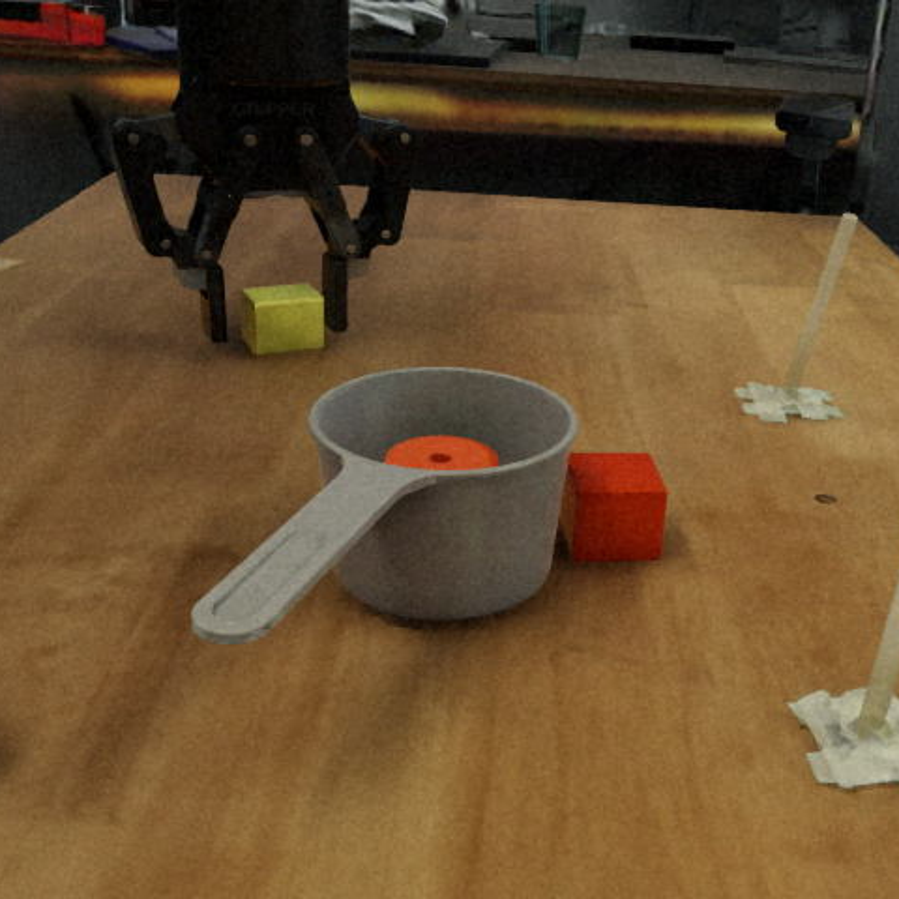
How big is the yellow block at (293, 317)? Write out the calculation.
Real size ≈ 4.2 cm
Opposite edges: (241, 322), (324, 315)
Apparent size = sqrt((324 - 241)^2 + (322 - 315)^2) = 83 px
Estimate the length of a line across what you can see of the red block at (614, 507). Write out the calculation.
Real size ≈ 4.1 cm
Opposite edges: (614, 453), (614, 561)
Apparent size = 561 - 453 = 108 px
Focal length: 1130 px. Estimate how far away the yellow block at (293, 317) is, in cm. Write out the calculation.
Depth = focal length * real size / apparent size = 1130 * 4.2 / 83 = 57.2 cm
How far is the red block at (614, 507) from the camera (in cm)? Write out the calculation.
Depth = focal length * real size / apparent size = 1130 * 4.1 / 108 = 42.9 cm
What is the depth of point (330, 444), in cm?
34.3
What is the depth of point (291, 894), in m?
0.262
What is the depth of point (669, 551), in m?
0.420
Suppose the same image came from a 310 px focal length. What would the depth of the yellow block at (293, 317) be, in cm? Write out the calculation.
Depth = focal length * real size / apparent size = 310 * 4.2 / 83 = 15.7 cm
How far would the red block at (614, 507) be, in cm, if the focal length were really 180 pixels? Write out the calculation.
Depth = focal length * real size / apparent size = 180 * 4.1 / 108 = 6.8 cm
